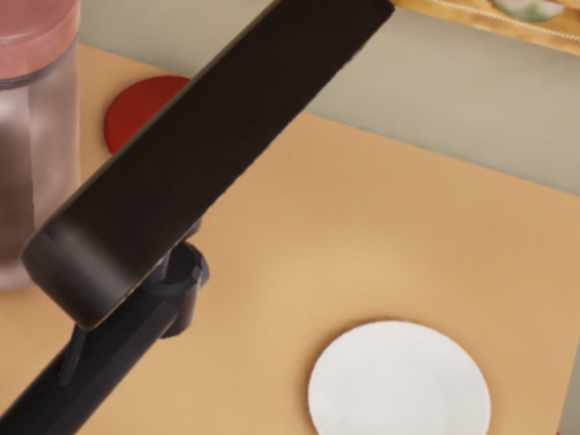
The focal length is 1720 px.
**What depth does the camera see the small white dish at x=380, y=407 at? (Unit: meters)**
0.882 metres

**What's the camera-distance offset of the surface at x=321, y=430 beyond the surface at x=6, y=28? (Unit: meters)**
0.122 metres

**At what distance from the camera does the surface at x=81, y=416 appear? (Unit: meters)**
0.597 metres

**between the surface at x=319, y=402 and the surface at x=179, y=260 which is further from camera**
the surface at x=319, y=402

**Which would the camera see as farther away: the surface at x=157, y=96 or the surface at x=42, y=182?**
the surface at x=157, y=96

